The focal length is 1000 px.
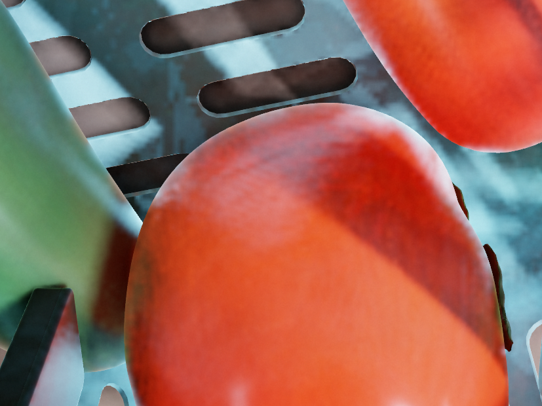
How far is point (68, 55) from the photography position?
0.208 meters

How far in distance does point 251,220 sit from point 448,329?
35 millimetres

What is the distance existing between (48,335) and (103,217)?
32mm

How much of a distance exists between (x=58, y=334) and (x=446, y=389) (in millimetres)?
68

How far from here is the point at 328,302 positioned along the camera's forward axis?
150mm

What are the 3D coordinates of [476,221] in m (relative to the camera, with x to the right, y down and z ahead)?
(0.048, 0.004, 0.229)

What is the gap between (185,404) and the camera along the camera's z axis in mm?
154

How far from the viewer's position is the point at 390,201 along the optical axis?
16.1 centimetres

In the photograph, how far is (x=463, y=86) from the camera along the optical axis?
0.153 m

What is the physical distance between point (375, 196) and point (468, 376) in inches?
1.25

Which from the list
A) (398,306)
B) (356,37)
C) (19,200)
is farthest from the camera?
(356,37)

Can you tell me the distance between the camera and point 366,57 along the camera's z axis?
20.3cm

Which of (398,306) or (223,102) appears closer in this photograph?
(398,306)

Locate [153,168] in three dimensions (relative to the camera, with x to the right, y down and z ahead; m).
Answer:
(-0.026, -0.008, 0.225)

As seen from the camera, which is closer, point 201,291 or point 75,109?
point 201,291

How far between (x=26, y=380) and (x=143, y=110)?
75 mm

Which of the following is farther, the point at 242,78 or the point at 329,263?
the point at 242,78

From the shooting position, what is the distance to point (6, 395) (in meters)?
0.156

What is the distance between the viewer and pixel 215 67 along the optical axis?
0.205 meters

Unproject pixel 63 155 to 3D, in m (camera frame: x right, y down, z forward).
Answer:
(-0.038, -0.009, 0.185)

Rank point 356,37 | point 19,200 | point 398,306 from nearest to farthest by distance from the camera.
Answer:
1. point 398,306
2. point 19,200
3. point 356,37

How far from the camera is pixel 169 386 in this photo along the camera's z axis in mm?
157

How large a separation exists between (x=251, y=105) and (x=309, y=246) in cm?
6.6
